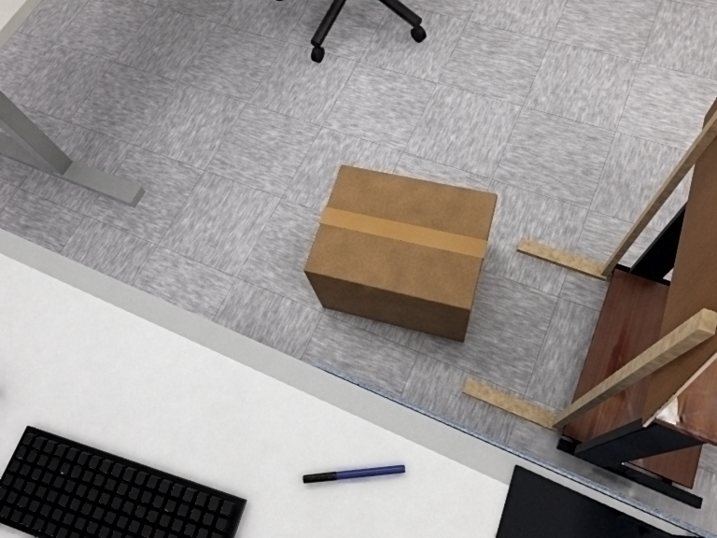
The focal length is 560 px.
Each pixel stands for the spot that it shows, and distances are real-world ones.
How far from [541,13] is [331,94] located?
0.803 metres

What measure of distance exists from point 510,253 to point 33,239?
5.063ft

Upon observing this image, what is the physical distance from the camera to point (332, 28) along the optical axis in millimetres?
2066

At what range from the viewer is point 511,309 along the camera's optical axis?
1565mm

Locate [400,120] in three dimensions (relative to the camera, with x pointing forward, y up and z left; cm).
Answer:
(186.6, 50.0, -14.3)

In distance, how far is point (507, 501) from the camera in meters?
0.724

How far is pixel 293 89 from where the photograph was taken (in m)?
1.972

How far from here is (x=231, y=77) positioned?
6.650 ft

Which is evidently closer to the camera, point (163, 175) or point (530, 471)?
point (530, 471)

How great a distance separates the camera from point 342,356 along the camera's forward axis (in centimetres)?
156.8

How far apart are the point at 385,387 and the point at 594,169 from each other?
92.6cm

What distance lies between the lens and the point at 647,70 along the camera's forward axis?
1831 mm

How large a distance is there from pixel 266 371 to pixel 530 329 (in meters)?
0.934

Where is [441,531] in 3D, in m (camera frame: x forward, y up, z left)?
(0.722, -0.341, -0.107)

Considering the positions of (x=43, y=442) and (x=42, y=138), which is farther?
(x=42, y=138)

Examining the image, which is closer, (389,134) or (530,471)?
(530,471)

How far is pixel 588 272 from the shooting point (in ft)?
5.130
